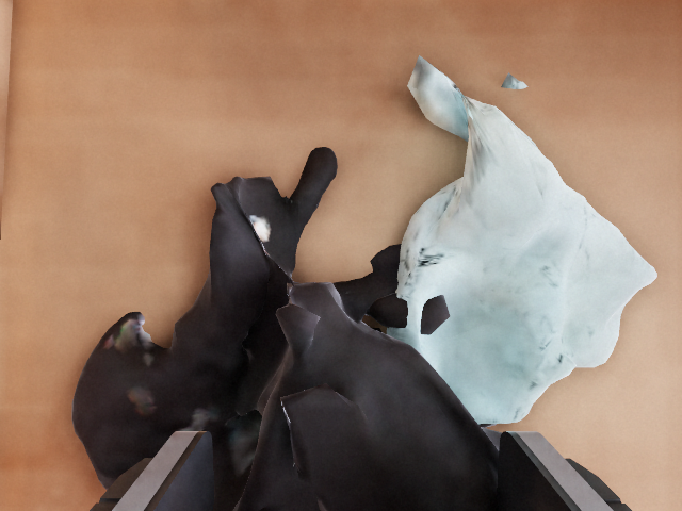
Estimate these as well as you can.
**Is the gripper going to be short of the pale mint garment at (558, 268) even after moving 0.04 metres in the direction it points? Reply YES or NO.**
NO.

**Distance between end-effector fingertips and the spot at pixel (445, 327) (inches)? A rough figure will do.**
Close to 2 inches.

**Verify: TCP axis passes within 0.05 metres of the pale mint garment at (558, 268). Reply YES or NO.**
NO.

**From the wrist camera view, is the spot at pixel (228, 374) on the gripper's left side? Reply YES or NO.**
YES.

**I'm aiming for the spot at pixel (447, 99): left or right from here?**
Should be right.

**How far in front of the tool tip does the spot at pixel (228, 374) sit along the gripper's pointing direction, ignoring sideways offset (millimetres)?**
About 37 millimetres, forward only.

